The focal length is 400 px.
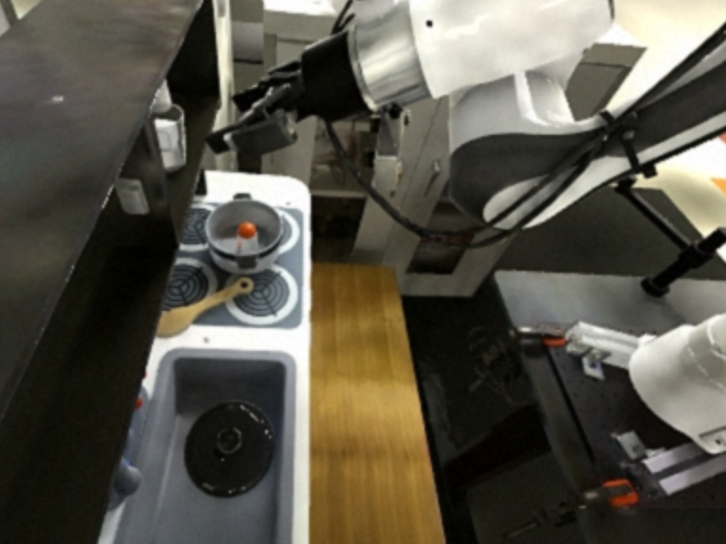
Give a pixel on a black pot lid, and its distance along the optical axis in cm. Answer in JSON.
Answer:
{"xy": [239, 465], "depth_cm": 52.9}

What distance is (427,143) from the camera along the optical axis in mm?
1149

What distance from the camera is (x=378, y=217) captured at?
4.460 feet

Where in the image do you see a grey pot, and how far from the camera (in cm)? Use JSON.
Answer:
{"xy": [232, 215], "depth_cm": 67.0}

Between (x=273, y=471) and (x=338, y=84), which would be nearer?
(x=338, y=84)

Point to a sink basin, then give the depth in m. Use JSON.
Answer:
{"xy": [245, 537], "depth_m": 0.502}

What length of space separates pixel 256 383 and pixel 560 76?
0.53m

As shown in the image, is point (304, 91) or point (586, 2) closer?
point (586, 2)

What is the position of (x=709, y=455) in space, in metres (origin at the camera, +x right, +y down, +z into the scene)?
(0.517, 0.274, 0.723)

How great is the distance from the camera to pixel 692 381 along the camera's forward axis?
0.66 m

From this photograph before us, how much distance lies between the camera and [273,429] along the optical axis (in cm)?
58.1

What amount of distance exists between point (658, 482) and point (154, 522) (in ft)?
2.26

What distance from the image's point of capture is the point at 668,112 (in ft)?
0.92

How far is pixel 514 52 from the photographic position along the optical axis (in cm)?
30.2

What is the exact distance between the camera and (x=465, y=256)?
1.60 metres

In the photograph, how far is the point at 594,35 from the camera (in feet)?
0.99

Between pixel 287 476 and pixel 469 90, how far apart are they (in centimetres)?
45.8

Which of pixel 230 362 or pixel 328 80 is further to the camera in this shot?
pixel 230 362

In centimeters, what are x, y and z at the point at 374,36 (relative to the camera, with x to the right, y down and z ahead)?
(0.5, -18.9, 31.0)

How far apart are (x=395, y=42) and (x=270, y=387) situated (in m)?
0.50
